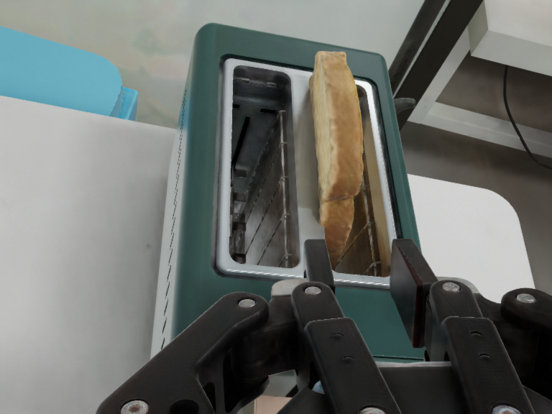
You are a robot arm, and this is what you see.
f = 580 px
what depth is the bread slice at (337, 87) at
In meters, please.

about 0.279 m

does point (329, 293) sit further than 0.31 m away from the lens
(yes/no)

no

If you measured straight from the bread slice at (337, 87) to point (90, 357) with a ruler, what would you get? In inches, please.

about 9.7 in

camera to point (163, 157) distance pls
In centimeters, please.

about 49.2 cm

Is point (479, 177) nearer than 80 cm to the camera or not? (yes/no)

no

